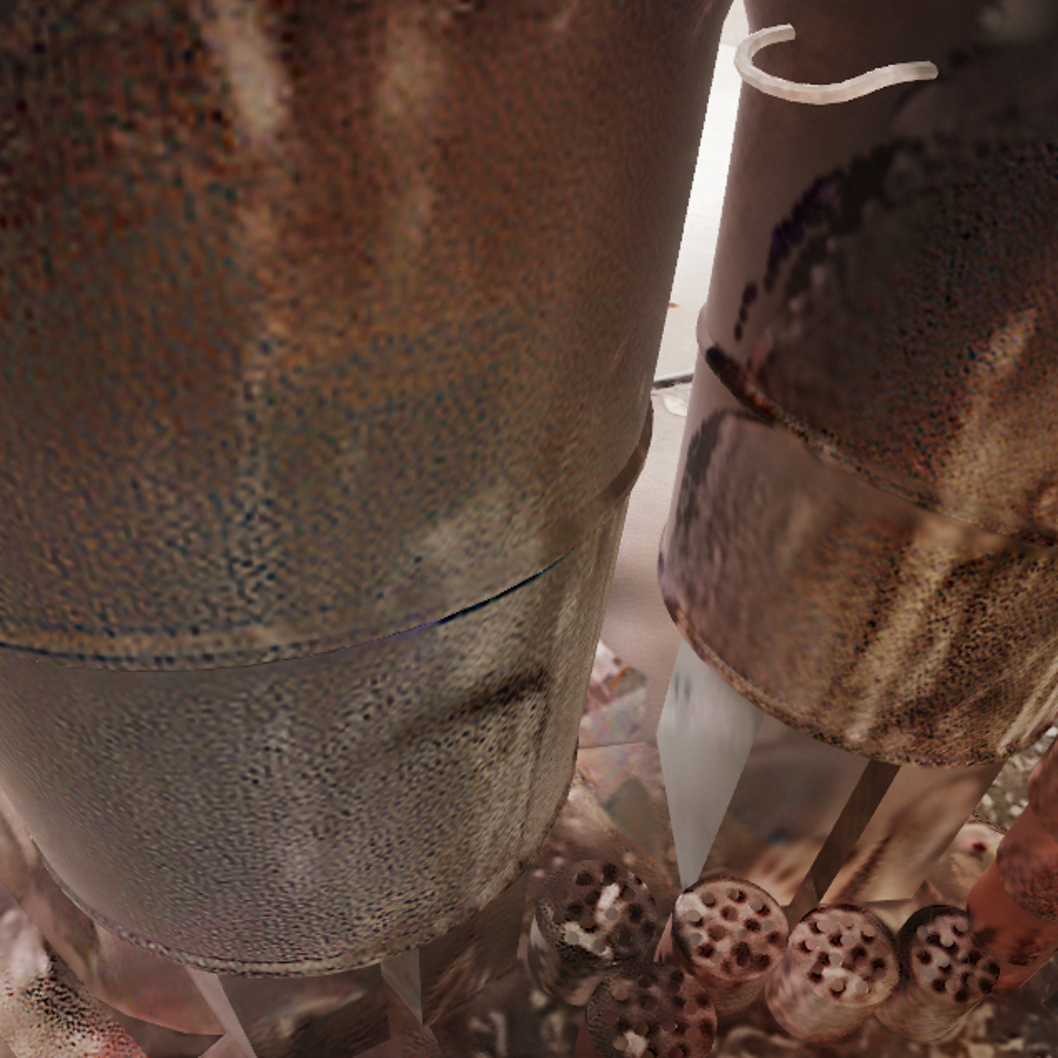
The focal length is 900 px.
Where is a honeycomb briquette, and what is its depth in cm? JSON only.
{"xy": [591, 944], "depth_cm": 69.6}
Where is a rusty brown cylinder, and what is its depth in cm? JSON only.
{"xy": [869, 431], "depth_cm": 44.0}
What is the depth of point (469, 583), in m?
0.284
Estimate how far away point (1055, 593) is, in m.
0.458
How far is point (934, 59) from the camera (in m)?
0.308
